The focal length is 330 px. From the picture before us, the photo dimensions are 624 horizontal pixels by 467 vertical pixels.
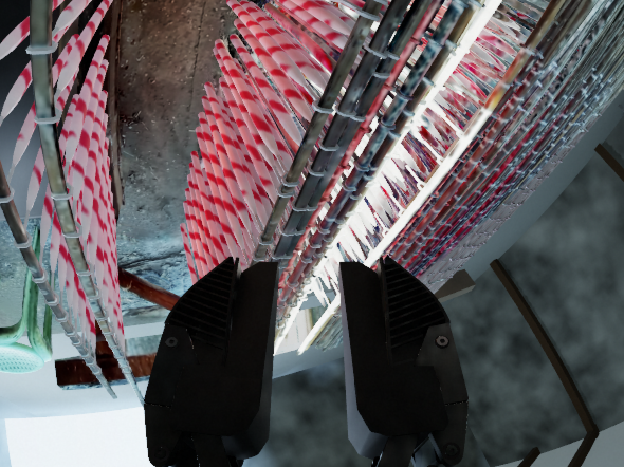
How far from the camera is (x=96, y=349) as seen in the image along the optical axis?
500 mm

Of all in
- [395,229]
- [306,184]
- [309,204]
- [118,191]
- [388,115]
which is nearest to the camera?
[388,115]

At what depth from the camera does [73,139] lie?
206mm

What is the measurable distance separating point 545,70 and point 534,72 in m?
0.025

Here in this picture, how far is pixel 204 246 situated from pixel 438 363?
479mm

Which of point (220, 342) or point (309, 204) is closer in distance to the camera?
point (220, 342)

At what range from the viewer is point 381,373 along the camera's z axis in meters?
0.097

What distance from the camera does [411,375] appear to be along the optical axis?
95mm

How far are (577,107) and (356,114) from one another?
0.371 m

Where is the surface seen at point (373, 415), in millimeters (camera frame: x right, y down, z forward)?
(18, 52, 84)

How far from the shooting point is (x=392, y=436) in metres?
0.079

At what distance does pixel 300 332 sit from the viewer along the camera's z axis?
682 millimetres

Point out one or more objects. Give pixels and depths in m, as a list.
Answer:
- grey rod (252, 120): 0.323 m
- drying rack (115, 175): 0.808 m

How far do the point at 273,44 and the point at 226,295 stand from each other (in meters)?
0.244

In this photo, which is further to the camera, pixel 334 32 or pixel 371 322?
pixel 334 32

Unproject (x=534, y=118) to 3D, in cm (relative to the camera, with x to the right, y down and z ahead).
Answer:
(26.5, -13.5, 31.8)

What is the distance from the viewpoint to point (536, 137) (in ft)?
1.202

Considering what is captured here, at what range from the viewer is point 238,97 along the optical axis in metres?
0.350
